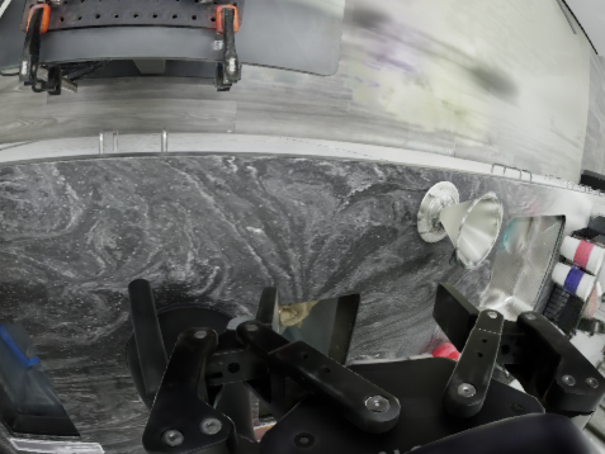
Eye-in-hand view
<question>What depth would a depth sensor at the camera report for the surface at (417, 105)? Reply in plain English.</question>
<answer>I'd say 140.1 cm.</answer>
<question>What depth would a depth sensor at the camera report for the coffee dripper cone near (474, 222)? Reply in plain English.</question>
<answer>I'd say 40.2 cm.</answer>
<question>What depth would a depth sensor at the camera report for the surface at (538, 221)? Reply in plain English.</question>
<answer>I'd say 86.5 cm.</answer>
<question>What depth would a depth sensor at the camera report for the surface at (265, 119)? Reply in plain English.</question>
<answer>I'd say 112.9 cm.</answer>
<question>What depth would a depth sensor at the camera report for the surface at (486, 296)? Reply in plain English.</question>
<answer>I'd say 89.9 cm.</answer>
<question>What depth would a depth sensor at the camera report for the surface at (416, 393)? Reply in plain English.</question>
<answer>I'd say 7.6 cm.</answer>
